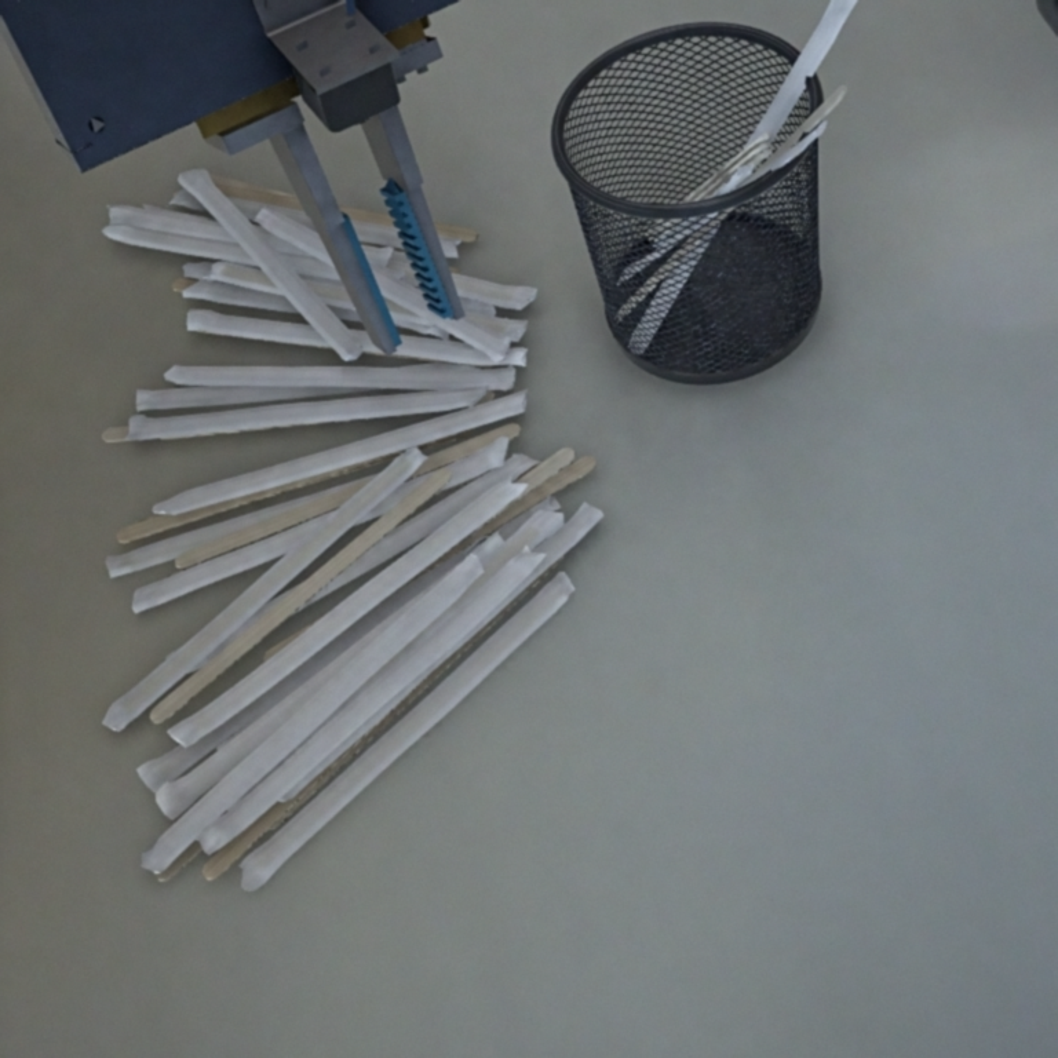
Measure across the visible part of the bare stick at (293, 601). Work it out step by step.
Physical size ≈ 14.0 cm
Edge pixels: (152, 720), (450, 469)
Size in the image = √((450 - 152)² + (720 - 469)²) = 390 px
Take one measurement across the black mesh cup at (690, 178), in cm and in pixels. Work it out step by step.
Physical size ≈ 12.8 cm
Edge pixels: (661, 27), (731, 381)
Size in the image = √((731 - 661)² + (381 - 27)²) = 361 px
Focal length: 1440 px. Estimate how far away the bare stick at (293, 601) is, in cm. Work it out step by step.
Distance from the camera = focal length · physical size / size in the image = 1440 · 14.0 / 390 = 51.7 cm
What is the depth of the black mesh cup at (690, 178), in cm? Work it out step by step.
Distance from the camera = focal length · physical size / size in the image = 1440 · 12.8 / 361 = 51.1 cm
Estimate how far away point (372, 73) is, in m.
0.41
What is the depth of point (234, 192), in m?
0.65
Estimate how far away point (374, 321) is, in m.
0.49
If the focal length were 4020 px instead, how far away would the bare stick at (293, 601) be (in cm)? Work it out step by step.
Distance from the camera = focal length · physical size / size in the image = 4020 · 14.0 / 390 = 144.3 cm
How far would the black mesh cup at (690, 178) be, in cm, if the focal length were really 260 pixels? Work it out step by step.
Distance from the camera = focal length · physical size / size in the image = 260 · 12.8 / 361 = 9.2 cm
